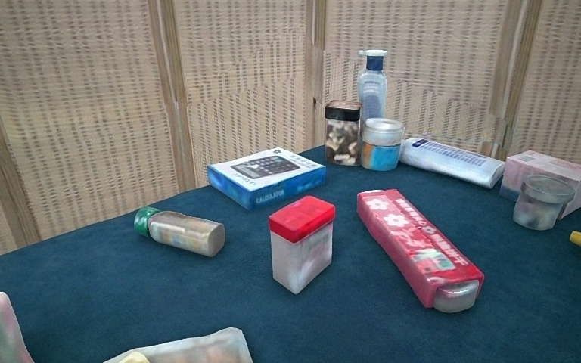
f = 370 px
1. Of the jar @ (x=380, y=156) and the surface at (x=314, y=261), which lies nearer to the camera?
The surface at (x=314, y=261).
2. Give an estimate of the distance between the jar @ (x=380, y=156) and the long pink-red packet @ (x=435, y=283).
32.9cm.
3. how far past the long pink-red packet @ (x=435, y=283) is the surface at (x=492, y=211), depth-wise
18.4cm.
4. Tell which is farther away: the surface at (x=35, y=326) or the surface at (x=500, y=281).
The surface at (x=500, y=281).
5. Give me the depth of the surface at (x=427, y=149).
65.0cm.
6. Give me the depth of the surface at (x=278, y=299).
37.3cm.
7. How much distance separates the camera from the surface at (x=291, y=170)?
58.6cm.
